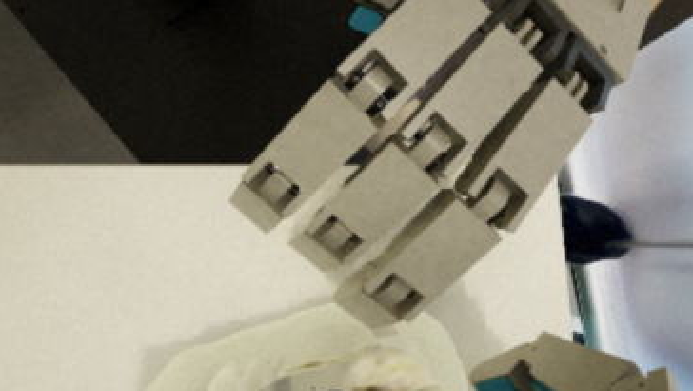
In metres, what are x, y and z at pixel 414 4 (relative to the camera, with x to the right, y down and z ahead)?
(0.027, -0.073, 0.136)

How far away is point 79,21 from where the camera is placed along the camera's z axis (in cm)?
67.2

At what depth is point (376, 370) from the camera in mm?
208

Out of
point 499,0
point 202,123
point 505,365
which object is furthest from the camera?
point 202,123

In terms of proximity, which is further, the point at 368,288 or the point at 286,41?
the point at 286,41

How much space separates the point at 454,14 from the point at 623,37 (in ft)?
0.318

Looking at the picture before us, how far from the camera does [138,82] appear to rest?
66.1 centimetres

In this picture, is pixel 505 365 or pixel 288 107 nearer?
pixel 505 365

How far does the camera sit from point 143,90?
66.0cm

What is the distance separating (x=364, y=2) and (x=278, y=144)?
0.169 m

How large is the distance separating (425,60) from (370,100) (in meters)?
0.026

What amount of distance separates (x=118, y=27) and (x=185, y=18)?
0.106 metres

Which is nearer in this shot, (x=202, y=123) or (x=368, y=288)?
(x=368, y=288)

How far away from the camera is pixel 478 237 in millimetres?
148

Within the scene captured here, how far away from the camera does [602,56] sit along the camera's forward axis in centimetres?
15.2

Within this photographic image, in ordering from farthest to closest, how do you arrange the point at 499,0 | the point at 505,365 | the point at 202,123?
the point at 202,123 → the point at 505,365 → the point at 499,0

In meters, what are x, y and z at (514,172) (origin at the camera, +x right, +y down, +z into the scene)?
(0.068, -0.010, 0.142)

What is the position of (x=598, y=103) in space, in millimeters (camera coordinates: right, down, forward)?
(107, -39, 143)

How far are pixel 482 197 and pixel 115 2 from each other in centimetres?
76.3

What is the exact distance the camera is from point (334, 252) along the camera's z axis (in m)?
0.179

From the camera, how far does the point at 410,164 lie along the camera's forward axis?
0.482ft

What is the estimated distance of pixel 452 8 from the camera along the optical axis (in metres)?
0.137

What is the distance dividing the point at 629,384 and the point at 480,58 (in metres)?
0.117
